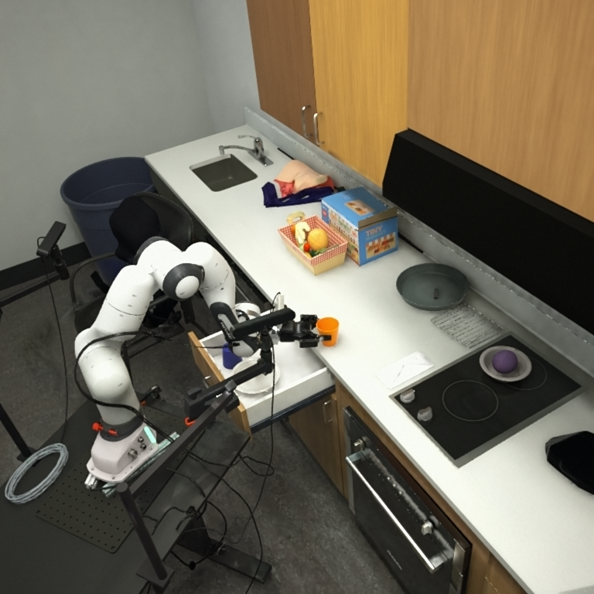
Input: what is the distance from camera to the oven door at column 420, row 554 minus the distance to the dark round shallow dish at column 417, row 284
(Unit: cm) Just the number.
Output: -49
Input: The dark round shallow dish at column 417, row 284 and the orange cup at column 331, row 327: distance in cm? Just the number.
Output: 41
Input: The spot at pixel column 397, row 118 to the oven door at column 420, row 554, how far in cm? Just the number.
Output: 123
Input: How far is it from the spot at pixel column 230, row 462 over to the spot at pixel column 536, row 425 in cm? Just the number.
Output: 89
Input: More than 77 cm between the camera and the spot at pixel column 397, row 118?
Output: Yes.
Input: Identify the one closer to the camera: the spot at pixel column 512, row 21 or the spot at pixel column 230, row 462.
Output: spot at pixel column 512, row 21
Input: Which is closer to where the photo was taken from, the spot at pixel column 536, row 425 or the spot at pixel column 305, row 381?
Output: spot at pixel column 536, row 425
